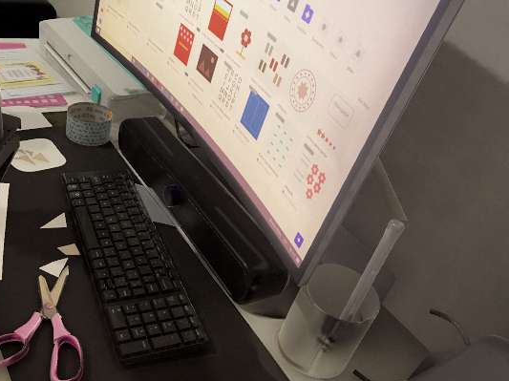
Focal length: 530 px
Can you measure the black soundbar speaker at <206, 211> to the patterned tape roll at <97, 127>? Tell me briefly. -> I'd say 290 mm.
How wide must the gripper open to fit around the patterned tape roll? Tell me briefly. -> It measures about 74 mm.
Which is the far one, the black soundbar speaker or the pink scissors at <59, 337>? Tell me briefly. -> My answer is the black soundbar speaker.
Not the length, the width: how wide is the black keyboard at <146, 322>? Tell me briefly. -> Looks like 104 mm.
